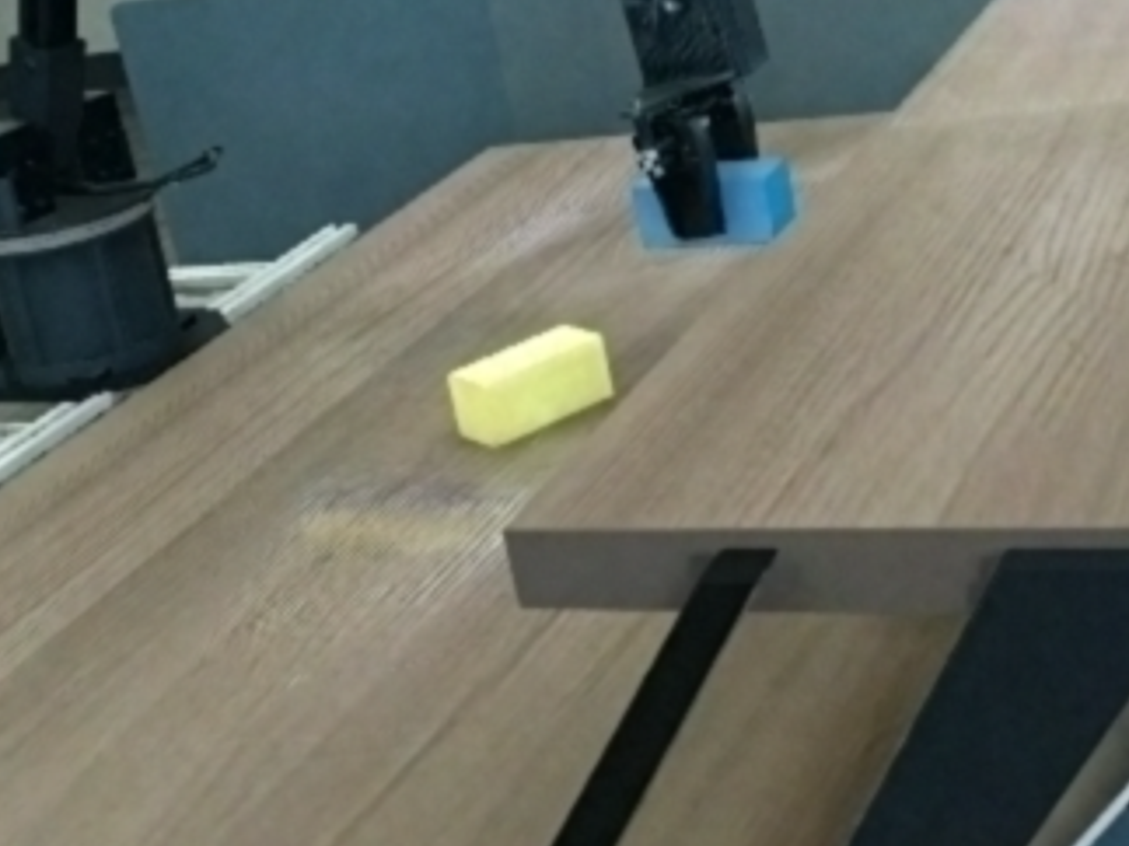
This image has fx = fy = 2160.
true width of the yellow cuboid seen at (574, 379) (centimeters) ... 4
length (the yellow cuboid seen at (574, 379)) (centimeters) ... 7
